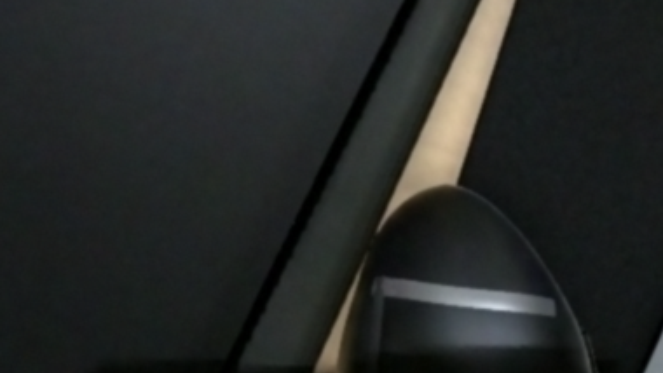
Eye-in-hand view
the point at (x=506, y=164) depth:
17.3 cm
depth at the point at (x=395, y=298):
15.0 cm
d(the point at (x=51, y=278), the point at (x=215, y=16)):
6.6 cm
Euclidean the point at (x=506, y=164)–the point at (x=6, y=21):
12.0 cm
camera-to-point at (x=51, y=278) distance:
14.5 cm
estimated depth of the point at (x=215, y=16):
14.2 cm
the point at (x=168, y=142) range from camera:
14.4 cm
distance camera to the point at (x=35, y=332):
14.6 cm
